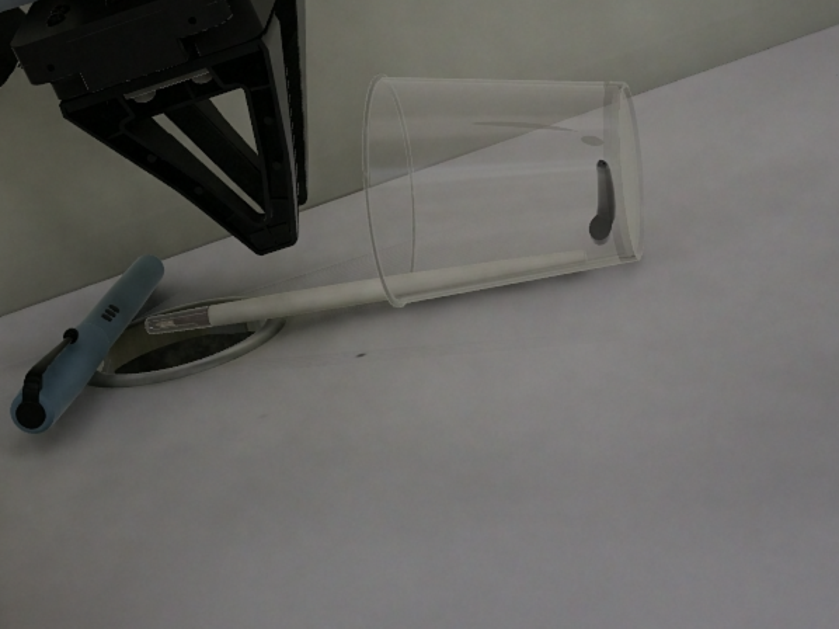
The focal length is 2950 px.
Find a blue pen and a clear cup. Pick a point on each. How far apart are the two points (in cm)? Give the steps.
Blue pen: at (122, 312), depth: about 93.9 cm
Clear cup: at (448, 153), depth: about 87.5 cm
Gap across the image: about 11.6 cm
Depth gap = 93.9 - 87.5 = 6.4 cm
Straight-line distance = sqrt(gap across the image^2 + depth gap^2) = sqrt(11.6^2 + 6.4^2) = 13.2 cm
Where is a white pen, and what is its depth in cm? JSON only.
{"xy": [256, 310], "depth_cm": 92.0}
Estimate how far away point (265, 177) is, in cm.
89.1
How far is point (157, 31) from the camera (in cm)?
83.4
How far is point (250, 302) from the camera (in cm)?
92.1
